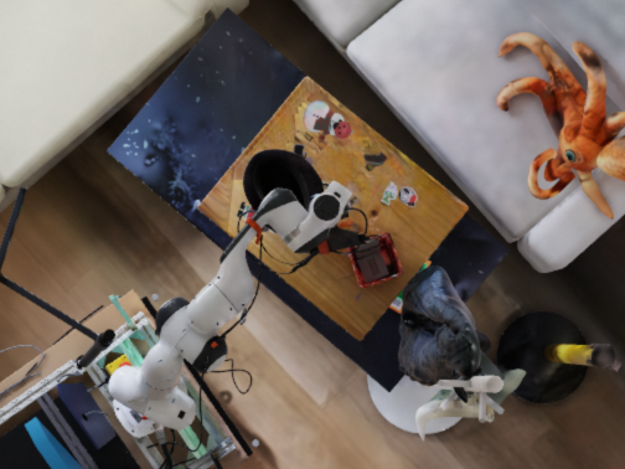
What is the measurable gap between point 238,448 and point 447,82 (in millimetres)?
1368

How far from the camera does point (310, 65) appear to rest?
553.6 cm

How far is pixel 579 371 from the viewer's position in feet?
17.825

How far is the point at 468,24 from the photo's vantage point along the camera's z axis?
5130 millimetres

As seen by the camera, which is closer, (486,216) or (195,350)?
(195,350)

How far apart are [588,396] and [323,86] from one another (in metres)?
1.422

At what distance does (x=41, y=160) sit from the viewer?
515.6 cm

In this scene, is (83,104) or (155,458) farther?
(83,104)

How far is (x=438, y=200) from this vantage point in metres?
4.562

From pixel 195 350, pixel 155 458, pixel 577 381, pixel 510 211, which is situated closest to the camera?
pixel 195 350

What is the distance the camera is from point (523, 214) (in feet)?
16.739

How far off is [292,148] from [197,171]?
2.024 feet

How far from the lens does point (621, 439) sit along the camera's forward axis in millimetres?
5452

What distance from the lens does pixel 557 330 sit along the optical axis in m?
5.435

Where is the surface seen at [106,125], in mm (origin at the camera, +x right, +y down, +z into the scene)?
(-723, -380, 5521)

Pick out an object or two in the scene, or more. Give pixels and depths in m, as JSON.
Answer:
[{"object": "grey blue puffer jacket", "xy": [450, 341], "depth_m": 4.141}, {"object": "yellow stanchion post", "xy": [549, 336], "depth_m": 5.426}, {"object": "red container", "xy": [392, 262], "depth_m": 4.546}, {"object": "orange plush toy", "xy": [594, 134], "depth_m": 4.901}]

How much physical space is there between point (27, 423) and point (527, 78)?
1916 millimetres

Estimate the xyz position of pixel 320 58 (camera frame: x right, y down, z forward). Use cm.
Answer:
(2.8, -61.6, 553.8)
